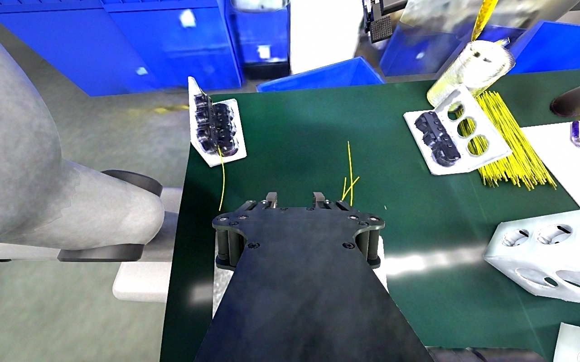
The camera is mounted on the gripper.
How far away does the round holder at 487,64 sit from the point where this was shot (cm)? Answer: 36.9 centimetres.
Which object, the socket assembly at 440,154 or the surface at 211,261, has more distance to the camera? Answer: The socket assembly at 440,154.
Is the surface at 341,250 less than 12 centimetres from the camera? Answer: Yes.
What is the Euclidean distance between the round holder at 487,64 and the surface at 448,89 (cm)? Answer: 7.1 centimetres.
